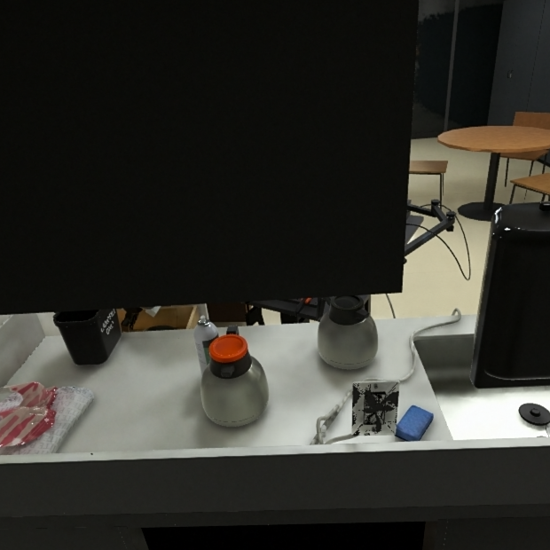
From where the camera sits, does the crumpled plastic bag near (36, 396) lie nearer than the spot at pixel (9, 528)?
no
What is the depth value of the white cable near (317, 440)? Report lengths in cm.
98.9 centimeters
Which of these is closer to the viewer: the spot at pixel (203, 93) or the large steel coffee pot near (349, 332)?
the spot at pixel (203, 93)
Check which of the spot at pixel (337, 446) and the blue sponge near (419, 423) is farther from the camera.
the blue sponge near (419, 423)
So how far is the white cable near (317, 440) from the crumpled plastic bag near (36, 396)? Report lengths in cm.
69.8 centimeters
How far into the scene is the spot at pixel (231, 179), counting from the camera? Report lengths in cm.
55.7 centimeters
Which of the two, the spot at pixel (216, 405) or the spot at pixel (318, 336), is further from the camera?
the spot at pixel (318, 336)
